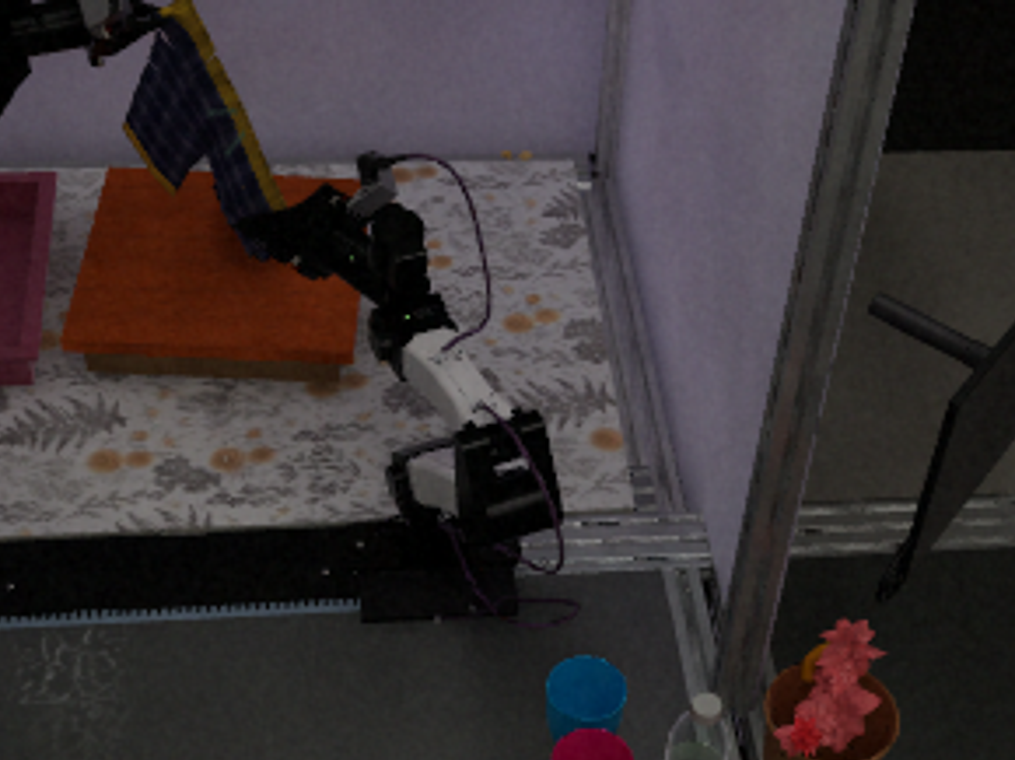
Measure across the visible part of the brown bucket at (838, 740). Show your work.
True span ≈ 13.8 cm
Opposite edges: (767, 731), (899, 731)
Span in pixels = 899 - 767 = 132 px
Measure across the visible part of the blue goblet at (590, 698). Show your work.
True span ≈ 8.3 cm
Opposite edges: (546, 698), (626, 698)
Span in pixels = 626 - 546 = 80 px
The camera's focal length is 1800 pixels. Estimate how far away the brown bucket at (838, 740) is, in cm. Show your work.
Depth = focal length × true span / span in pixels = 1800 × 13.8 / 132 = 188.2 cm
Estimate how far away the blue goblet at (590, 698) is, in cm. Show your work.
Depth = focal length × true span / span in pixels = 1800 × 8.3 / 80 = 186.8 cm
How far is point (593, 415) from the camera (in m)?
2.305
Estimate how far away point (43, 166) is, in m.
2.590
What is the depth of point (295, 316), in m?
2.283
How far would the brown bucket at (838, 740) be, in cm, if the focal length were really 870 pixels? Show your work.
Depth = focal length × true span / span in pixels = 870 × 13.8 / 132 = 91.0 cm
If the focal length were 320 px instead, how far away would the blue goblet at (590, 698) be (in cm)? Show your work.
Depth = focal length × true span / span in pixels = 320 × 8.3 / 80 = 33.2 cm
